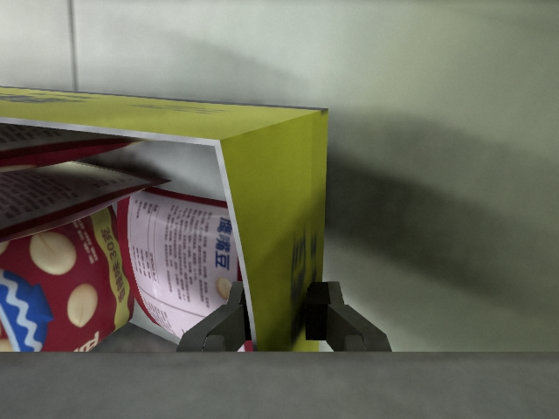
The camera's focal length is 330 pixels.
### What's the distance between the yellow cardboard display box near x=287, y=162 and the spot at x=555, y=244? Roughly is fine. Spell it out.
Twelve centimetres

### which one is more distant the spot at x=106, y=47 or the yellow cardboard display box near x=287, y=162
The spot at x=106, y=47

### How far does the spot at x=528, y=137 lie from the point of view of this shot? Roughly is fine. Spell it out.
Twelve centimetres

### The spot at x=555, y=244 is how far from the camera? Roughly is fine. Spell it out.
Thirteen centimetres

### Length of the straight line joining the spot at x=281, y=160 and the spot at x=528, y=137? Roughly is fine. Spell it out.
Ten centimetres

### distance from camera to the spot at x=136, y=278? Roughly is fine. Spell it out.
Twenty centimetres

